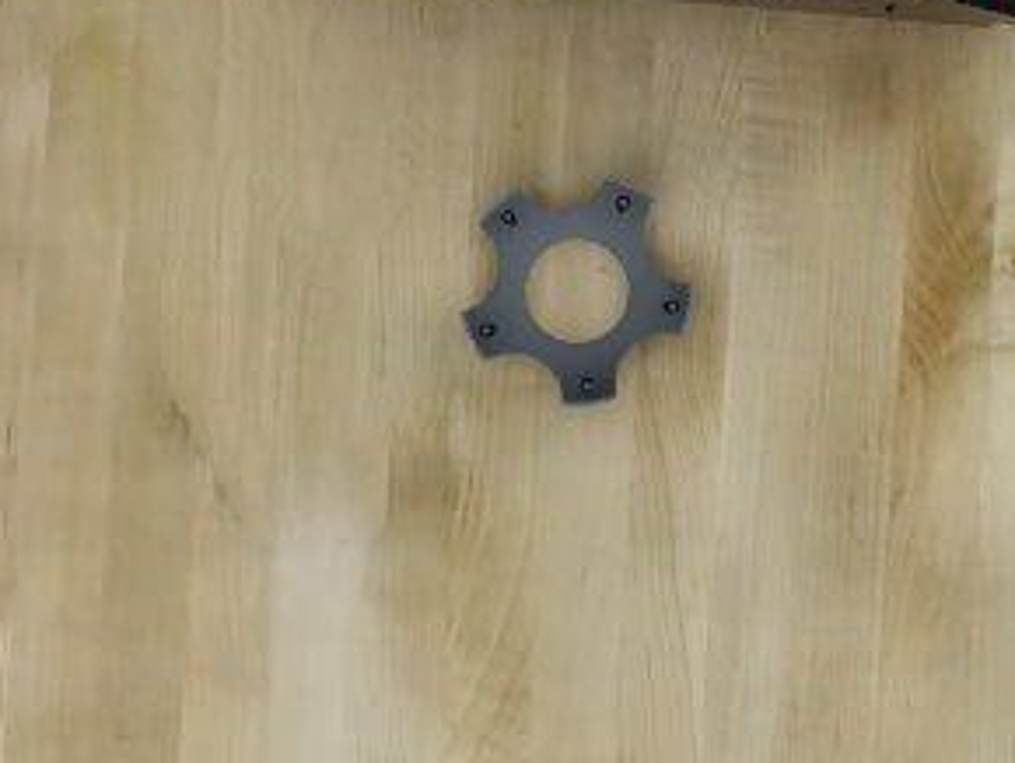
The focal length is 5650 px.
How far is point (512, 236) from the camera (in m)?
2.757
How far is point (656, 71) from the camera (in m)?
2.776
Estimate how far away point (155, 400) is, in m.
2.767
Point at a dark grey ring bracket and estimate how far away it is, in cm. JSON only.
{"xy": [488, 330], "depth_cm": 273.7}
